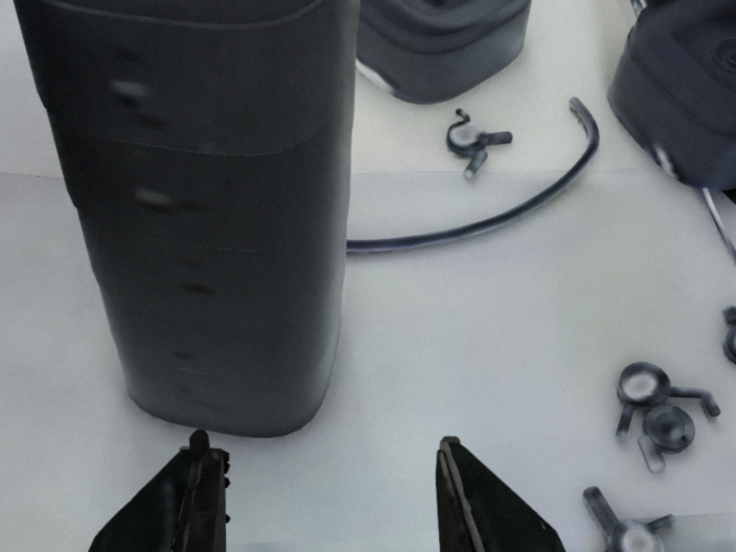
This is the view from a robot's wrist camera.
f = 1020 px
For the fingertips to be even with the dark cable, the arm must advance twenty-eight centimetres.
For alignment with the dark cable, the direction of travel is right.
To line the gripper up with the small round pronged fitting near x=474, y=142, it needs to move eight centimetres to the right.
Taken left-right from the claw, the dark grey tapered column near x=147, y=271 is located five centimetres to the left.
